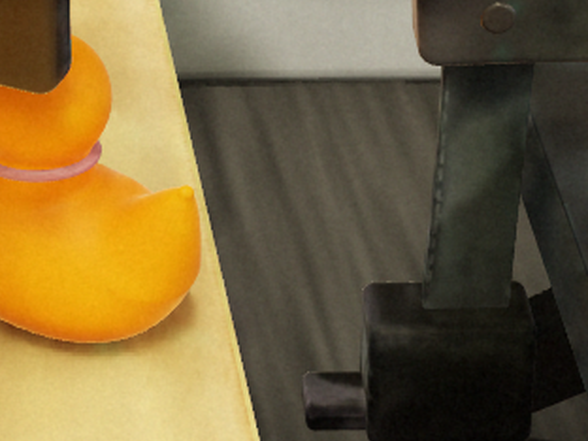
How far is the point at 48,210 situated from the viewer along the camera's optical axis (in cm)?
50.4

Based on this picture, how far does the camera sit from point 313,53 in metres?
2.068

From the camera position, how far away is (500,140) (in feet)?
1.969

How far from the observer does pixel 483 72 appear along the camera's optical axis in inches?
23.24

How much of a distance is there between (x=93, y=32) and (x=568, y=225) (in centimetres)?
11.1

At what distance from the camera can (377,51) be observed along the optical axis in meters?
2.072

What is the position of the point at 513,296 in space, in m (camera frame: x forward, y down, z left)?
(0.628, 0.016, -0.047)

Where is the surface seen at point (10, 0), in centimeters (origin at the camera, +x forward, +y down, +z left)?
(46.8, -3.5, 4.6)

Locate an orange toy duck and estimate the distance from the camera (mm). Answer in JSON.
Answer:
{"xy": [68, 262], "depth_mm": 500}

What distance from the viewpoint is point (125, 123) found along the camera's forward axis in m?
0.578

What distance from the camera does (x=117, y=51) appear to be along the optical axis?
60.2cm

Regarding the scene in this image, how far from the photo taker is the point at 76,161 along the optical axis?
504 mm
